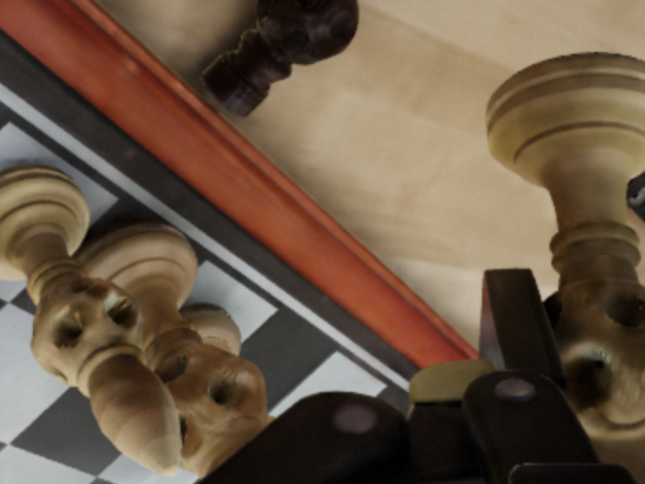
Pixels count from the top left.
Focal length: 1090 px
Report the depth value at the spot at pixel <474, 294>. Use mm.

433 millimetres

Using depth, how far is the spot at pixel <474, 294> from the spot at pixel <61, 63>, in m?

0.229 metres

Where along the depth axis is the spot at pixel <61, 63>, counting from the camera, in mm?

247 millimetres

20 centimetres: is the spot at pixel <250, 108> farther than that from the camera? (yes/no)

yes

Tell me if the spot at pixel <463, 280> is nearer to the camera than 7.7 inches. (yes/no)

no

